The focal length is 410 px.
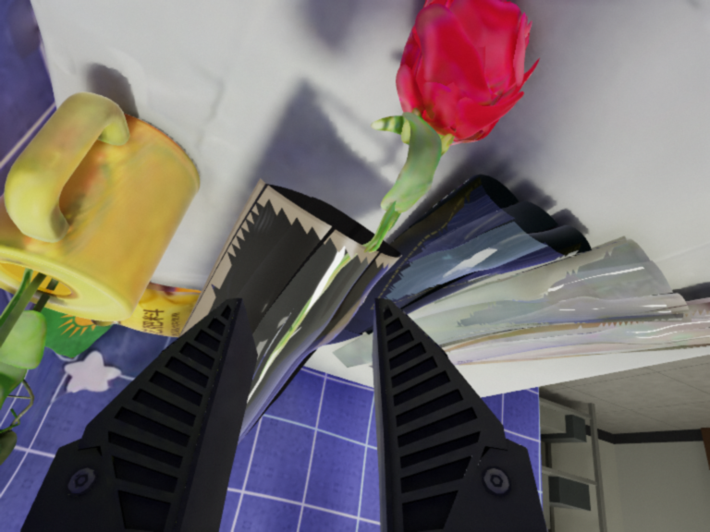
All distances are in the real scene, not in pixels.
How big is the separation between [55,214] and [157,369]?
0.545ft

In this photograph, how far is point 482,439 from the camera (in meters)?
0.086

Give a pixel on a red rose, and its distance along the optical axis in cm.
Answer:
(482, 78), 15.8 cm

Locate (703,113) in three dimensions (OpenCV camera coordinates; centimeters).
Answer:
(16.9, -7.4, 20.2)

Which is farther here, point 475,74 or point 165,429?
point 475,74

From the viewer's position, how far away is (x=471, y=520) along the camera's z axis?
0.076 meters

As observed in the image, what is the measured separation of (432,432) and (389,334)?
27 mm

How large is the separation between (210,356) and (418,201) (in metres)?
0.223

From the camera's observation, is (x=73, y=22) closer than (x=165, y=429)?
No

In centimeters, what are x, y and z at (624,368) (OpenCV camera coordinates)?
(31.3, 12.0, 48.2)

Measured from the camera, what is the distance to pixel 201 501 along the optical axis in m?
0.085

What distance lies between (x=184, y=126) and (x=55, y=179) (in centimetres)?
9.3

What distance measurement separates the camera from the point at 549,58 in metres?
0.193

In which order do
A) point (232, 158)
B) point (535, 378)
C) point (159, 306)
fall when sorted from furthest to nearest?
point (535, 378)
point (159, 306)
point (232, 158)

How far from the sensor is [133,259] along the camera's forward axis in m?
0.258

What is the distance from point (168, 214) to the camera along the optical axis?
0.285 meters

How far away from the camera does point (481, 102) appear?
0.164m

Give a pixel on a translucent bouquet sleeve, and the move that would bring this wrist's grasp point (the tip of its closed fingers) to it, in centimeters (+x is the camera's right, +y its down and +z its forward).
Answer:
(630, 287), offset (20.9, -0.3, 17.2)

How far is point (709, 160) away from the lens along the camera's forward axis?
0.223m
